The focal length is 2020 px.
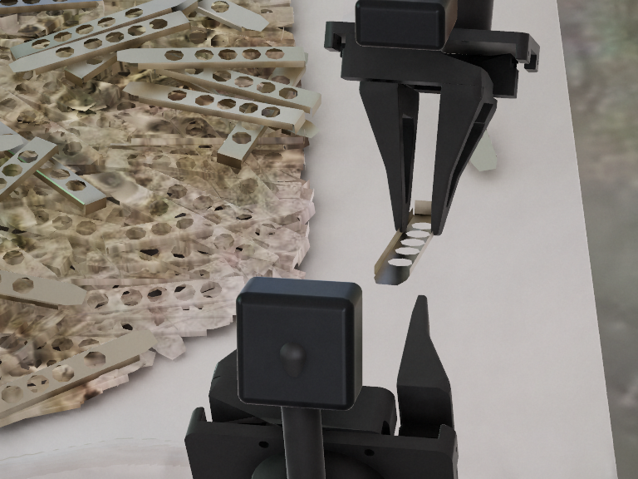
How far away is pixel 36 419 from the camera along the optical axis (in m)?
1.089

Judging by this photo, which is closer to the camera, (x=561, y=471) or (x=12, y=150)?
(x=561, y=471)

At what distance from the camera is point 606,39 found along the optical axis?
8.673ft

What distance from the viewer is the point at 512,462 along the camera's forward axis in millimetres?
1040

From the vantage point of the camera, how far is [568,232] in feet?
3.849

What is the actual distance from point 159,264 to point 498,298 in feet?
0.640

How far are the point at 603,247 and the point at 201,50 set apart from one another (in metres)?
1.130

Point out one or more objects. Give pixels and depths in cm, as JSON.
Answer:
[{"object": "metal bracket", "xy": [387, 270], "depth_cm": 96.5}, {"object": "perforated metal bar", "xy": [226, 150], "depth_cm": 121.9}]

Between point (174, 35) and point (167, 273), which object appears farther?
point (174, 35)

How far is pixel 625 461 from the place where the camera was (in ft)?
6.828

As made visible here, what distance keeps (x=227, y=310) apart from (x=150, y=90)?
198 millimetres

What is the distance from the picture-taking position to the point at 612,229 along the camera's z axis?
235.7cm

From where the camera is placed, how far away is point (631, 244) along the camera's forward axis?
2334 mm

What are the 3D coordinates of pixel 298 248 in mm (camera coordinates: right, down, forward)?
(-12, 5, 1165)

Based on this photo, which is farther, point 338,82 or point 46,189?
point 338,82

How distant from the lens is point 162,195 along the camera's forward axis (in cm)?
120.2

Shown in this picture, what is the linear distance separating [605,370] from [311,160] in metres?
1.011

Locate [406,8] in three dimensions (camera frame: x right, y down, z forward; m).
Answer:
(0.040, -0.105, 0.917)
